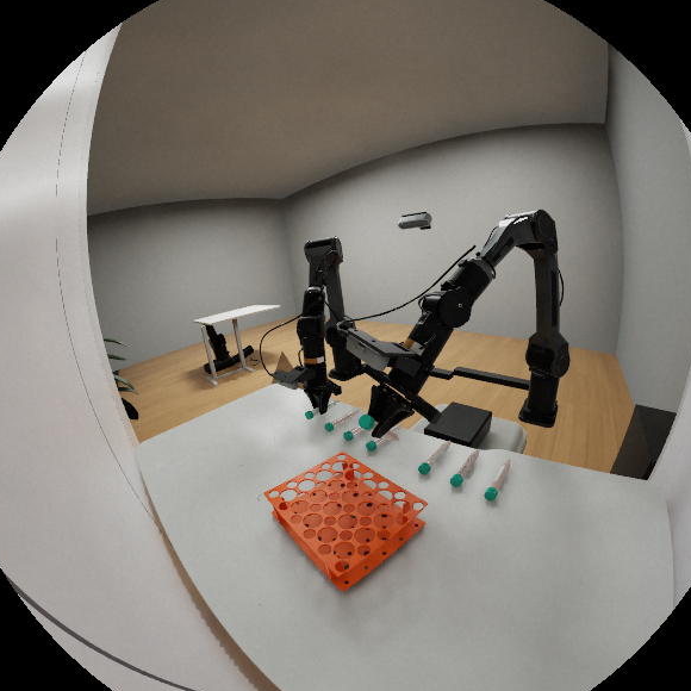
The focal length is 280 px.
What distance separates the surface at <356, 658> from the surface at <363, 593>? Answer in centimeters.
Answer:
9.8 centimeters
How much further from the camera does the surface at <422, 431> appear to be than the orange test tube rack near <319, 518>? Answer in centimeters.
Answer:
Close to 71.9 centimeters.
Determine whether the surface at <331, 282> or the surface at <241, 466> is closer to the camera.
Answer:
The surface at <241, 466>.
